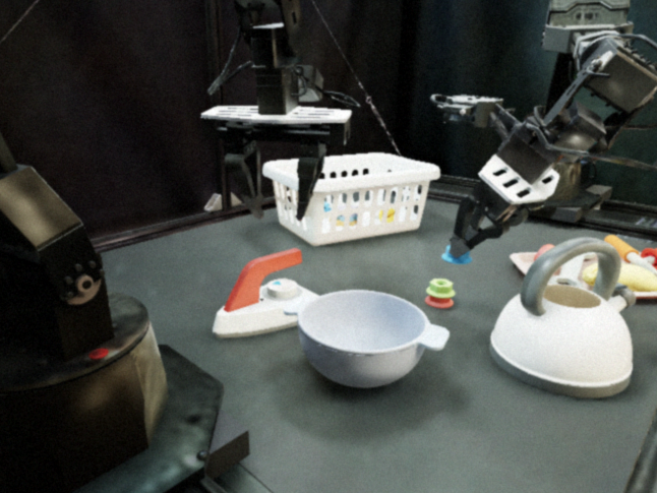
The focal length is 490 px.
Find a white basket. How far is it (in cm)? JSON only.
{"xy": [402, 179], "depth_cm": 79.1}
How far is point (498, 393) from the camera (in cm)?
43.0
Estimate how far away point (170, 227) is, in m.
0.849
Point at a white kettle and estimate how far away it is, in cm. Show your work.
Pixel: (559, 346)
Opposite edges: (559, 395), (566, 241)
Size in the image = √((566 - 559)² + (395 - 241)²) = 154 px
Physical size ≈ 13.6 cm
Distance = focal length × physical size / size in the image = 490 × 13.6 / 154 = 43.3 cm
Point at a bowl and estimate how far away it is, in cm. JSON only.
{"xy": [361, 327], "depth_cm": 50.1}
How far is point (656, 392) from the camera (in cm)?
42.9
